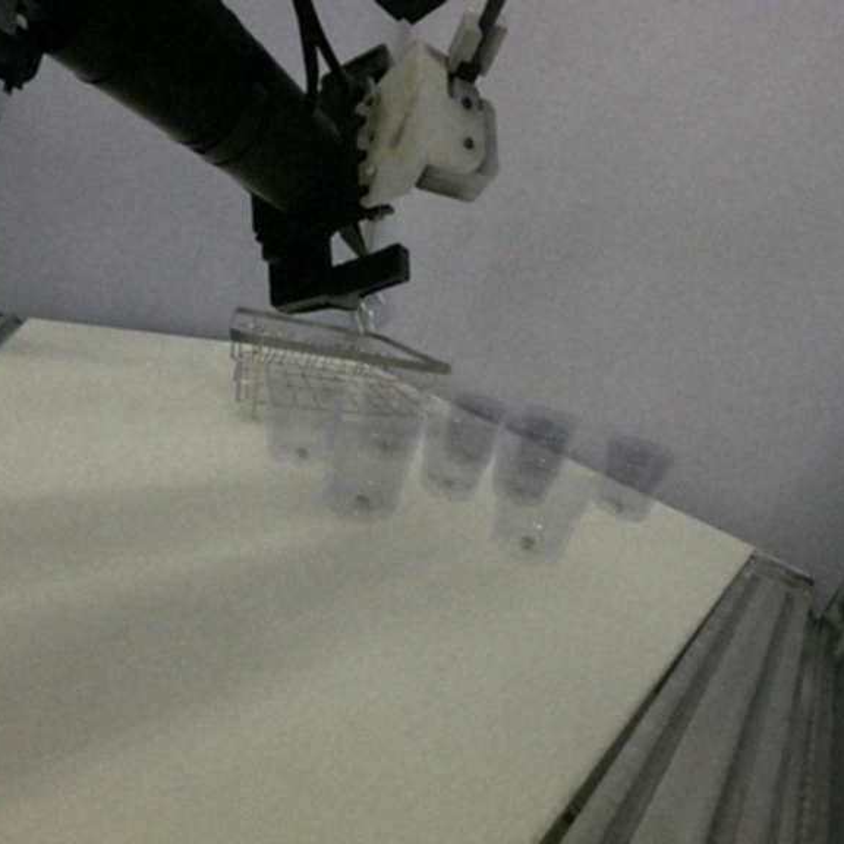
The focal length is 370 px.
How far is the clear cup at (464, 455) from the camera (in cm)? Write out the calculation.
True size ≈ 7.1 cm
Endpoints: (423, 442), (487, 463)
Size in pixels = √((487 - 423)² + (463 - 442)²) = 67 px
Distance from the camera = focal length × true size / size in pixels = 370 × 7.1 / 67 = 39.2 cm
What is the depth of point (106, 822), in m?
0.120
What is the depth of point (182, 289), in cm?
90.5
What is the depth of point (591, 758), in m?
0.174
